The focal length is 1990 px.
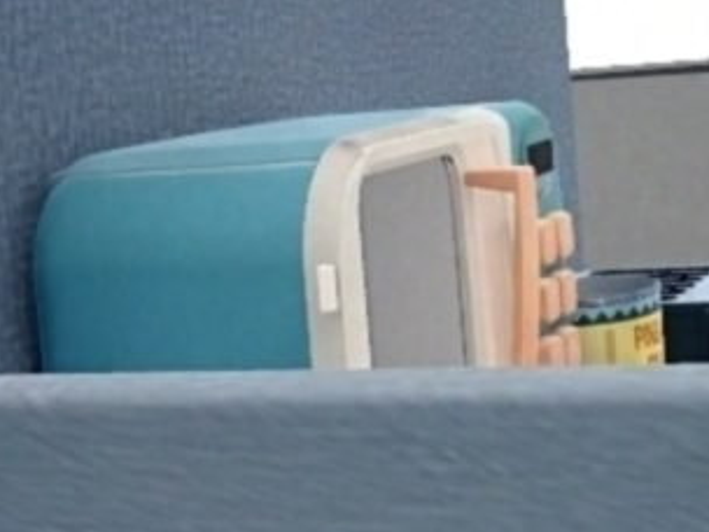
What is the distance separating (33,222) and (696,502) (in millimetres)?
335

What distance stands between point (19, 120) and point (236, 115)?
156 mm

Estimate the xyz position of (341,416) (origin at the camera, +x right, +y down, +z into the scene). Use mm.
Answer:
(-2, 27, 363)

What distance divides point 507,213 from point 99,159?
162 millimetres

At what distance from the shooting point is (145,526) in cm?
42.1

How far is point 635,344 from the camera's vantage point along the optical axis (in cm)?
89.2

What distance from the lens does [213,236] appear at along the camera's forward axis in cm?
60.8

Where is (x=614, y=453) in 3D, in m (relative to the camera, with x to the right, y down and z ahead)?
(0.046, 0.033, 0.352)

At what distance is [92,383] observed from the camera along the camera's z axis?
0.388 m

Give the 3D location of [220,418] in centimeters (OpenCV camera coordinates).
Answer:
(-2.5, 2.8, 37.3)

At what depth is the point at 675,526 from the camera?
371mm

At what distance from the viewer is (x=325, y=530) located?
40.5 centimetres

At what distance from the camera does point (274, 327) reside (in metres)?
0.602

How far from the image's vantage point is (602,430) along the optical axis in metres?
0.346

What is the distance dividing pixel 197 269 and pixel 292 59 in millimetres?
243

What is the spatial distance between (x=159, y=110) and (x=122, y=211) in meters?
0.111

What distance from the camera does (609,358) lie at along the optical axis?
2.914 ft
